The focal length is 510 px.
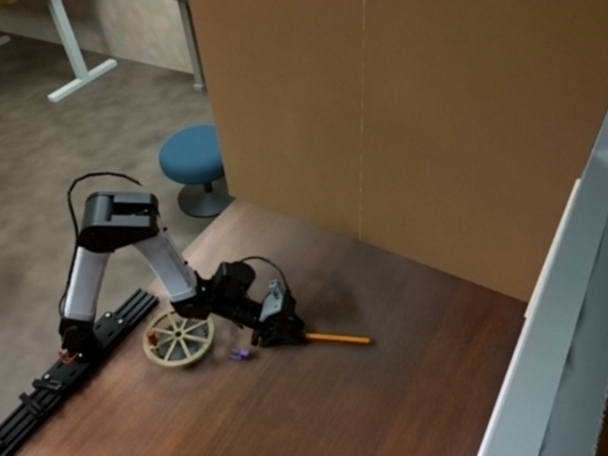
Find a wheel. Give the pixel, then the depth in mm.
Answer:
[188,340], 1073 mm

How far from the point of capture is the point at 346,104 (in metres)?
1.044

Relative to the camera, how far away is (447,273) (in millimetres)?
1195

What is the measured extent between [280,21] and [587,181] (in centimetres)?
60.9

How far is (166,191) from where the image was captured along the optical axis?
2.678 m

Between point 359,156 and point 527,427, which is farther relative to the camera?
point 359,156

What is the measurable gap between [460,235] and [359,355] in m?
0.331

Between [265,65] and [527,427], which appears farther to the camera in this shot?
[265,65]

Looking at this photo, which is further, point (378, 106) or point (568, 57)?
point (378, 106)

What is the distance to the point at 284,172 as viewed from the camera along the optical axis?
126.9 cm

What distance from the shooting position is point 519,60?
0.817 meters

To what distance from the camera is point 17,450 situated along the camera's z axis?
93.3 cm

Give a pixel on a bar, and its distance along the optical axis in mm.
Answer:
(346, 340), 1061 mm

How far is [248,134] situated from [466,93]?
0.543 metres

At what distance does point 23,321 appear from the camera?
209.2 centimetres

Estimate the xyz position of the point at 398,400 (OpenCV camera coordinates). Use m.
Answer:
(0.177, 0.326, 0.975)

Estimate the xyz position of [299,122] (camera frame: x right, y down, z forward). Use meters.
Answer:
(-0.011, -0.236, 1.137)

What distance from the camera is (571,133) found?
33.37 inches

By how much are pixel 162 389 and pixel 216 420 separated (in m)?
0.136
